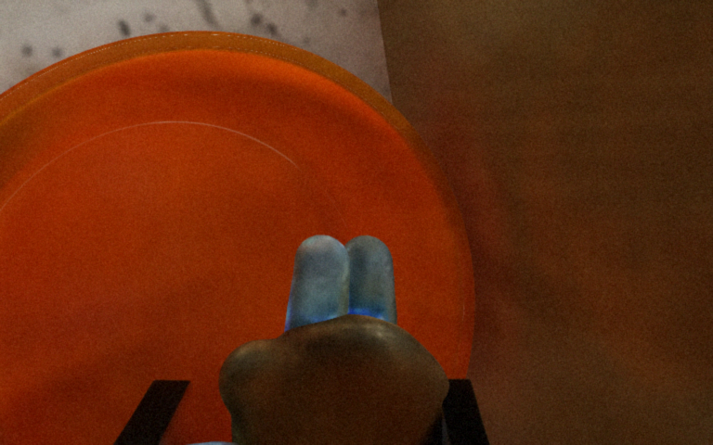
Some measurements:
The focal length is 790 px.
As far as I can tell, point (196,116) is 0.227 m from the camera.
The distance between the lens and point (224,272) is 0.241 m.
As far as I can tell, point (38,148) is 0.206 m from the camera.
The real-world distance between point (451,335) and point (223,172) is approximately 0.084 m.
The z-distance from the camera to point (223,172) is 0.236 m.
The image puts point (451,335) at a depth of 0.240 m.
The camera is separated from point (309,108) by 0.225 m.
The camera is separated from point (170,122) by 0.225 m.
